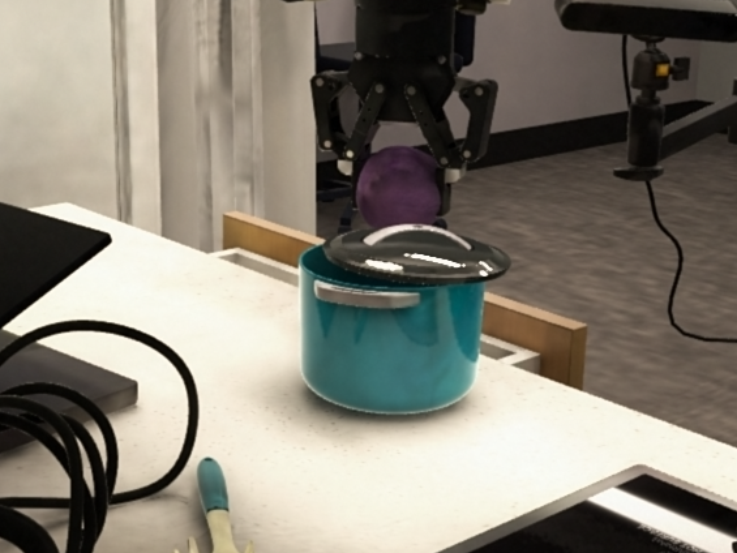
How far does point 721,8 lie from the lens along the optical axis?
1255mm

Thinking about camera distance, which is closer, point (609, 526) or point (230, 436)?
point (609, 526)

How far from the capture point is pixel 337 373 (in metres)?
0.80

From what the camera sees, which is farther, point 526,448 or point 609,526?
point 526,448

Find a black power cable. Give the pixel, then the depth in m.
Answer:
(195, 411), 0.679 m

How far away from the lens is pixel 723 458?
0.77 meters

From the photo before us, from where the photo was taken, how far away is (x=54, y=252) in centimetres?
75.7

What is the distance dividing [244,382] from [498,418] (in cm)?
15.9

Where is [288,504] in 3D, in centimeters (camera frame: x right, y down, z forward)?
(-4.0, 11.4, 69.2)

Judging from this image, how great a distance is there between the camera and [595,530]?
26.31 inches

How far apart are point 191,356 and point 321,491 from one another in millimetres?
210

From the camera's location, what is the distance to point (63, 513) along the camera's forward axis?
0.67m

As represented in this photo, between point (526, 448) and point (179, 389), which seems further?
point (179, 389)

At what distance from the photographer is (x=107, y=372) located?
0.82 metres

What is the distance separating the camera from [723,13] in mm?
1246

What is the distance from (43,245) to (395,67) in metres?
0.35

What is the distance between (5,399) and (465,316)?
1.007 ft

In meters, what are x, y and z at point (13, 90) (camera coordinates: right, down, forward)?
(-0.336, -0.176, 1.278)
